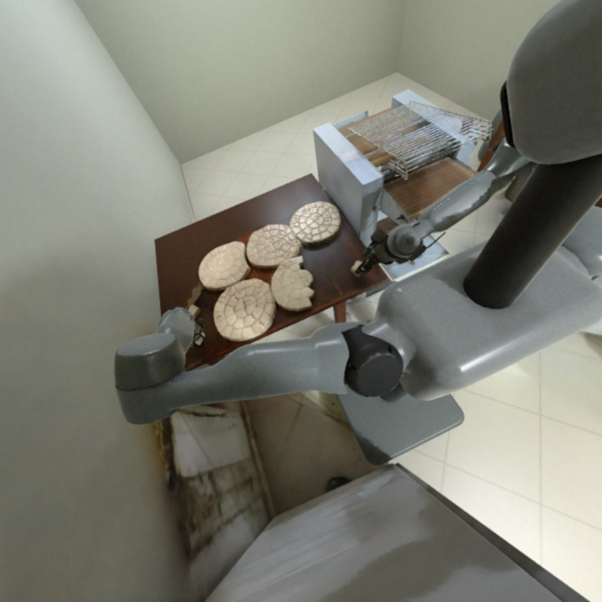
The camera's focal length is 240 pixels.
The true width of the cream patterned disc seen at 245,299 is 270 millimeters.
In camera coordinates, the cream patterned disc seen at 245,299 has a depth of 1041 millimeters.
